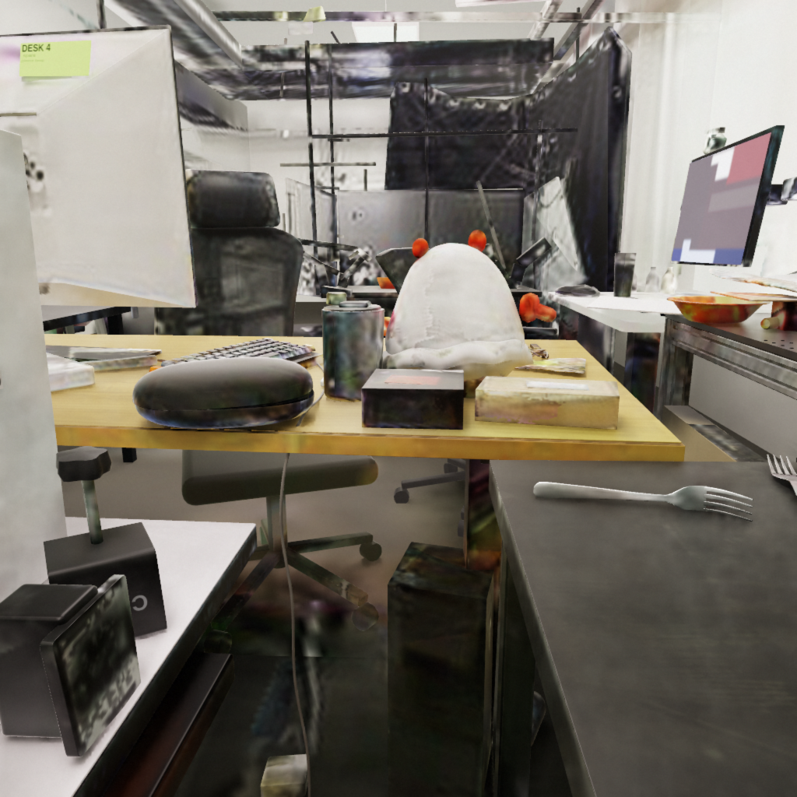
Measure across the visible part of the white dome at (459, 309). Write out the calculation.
True size ≈ 17.9 cm
Endpoints: (401, 287), (524, 335)
Size in pixels = √((524 - 401)² + (335 - 287)²) = 132 px
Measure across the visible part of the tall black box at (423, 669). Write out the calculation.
True size ≈ 17.7 cm
Endpoints: (387, 669), (491, 669)
Size in pixels = 491 - 387 = 104 px
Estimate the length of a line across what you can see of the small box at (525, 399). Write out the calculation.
True size ≈ 15.9 cm
Endpoints: (475, 396), (618, 405)
Size in pixels = √((618 - 475)² + (405 - 396)²) = 143 px
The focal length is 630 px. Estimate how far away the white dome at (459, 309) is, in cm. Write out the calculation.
Distance from the camera = focal length × true size / size in pixels = 630 × 17.9 / 132 = 85.4 cm
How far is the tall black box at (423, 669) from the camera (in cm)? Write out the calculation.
Distance from the camera = focal length × true size / size in pixels = 630 × 17.7 / 104 = 107.2 cm
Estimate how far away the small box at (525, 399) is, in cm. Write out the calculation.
Distance from the camera = focal length × true size / size in pixels = 630 × 15.9 / 143 = 70.0 cm
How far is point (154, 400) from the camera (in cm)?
67.3
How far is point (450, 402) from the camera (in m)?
0.707
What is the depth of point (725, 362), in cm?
108.8
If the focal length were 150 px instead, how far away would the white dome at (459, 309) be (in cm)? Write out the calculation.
Distance from the camera = focal length × true size / size in pixels = 150 × 17.9 / 132 = 20.3 cm
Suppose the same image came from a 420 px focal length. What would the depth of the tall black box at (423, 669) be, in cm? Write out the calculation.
Distance from the camera = focal length × true size / size in pixels = 420 × 17.7 / 104 = 71.5 cm
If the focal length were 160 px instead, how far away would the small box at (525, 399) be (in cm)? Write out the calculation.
Distance from the camera = focal length × true size / size in pixels = 160 × 15.9 / 143 = 17.8 cm
